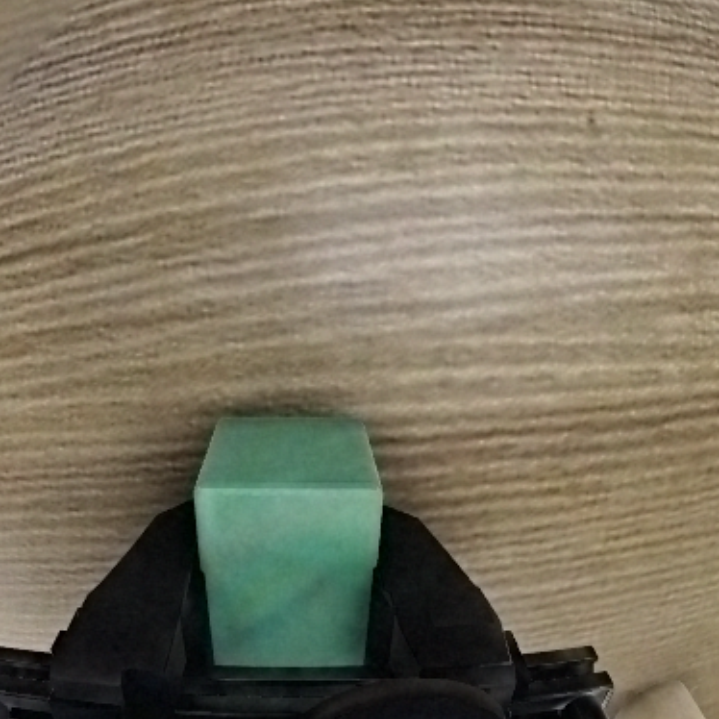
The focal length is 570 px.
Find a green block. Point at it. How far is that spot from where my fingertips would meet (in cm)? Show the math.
Where the fingertips would meet: pixel (289, 546), depth ≈ 11.6 cm
Green block: pixel (252, 520), depth ≈ 8.7 cm
Ahead = object depth - fingertip depth = 8.7 - 11.6 = -2.9 cm
Right of the fingertips ≈ -0.5 cm
Down from the fingertips ≈ -1.0 cm
Straight-line distance = √(ahead² + right² + down²) = √((-2.9)² + (-0.5)² + (-1.0)²) = 3.1 cm
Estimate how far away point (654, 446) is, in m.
0.116
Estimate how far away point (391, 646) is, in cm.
7.9
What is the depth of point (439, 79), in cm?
8.8
